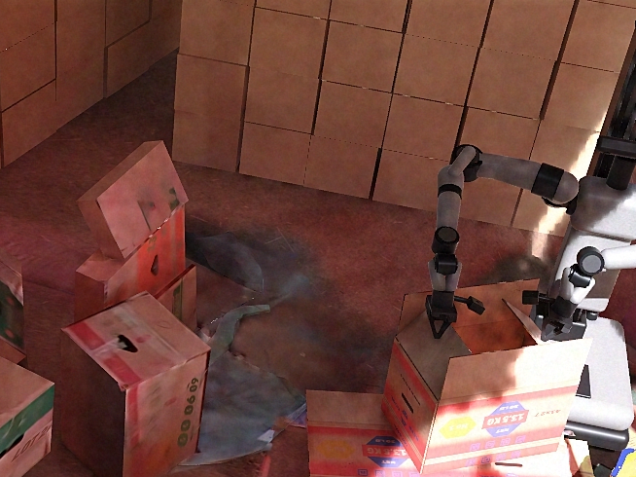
Does a 0.1 metres opening suffice to grasp the cardboard box at (118,224) across its width? Answer yes or no.
no

What's the 3D distance the grey plastic sheet at (245,388) to the cardboard box at (118,224)? Tell me briefly.
Looks like 0.70 metres.

